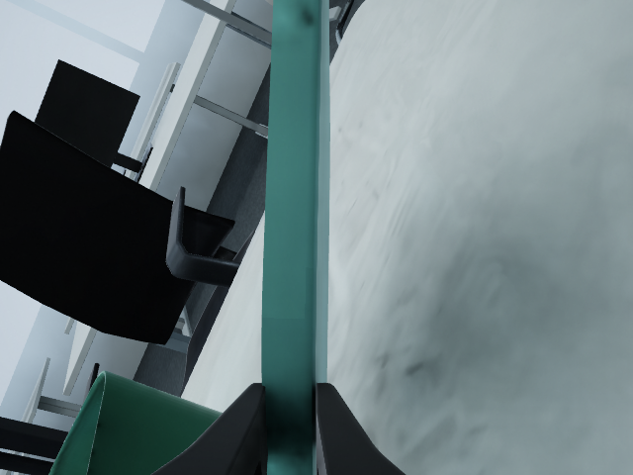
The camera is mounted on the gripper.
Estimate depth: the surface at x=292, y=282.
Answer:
4.4 in
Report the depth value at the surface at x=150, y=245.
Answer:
56.1 in
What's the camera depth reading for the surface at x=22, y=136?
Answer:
51.0 in
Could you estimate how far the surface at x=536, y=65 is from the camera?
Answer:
13.3 in
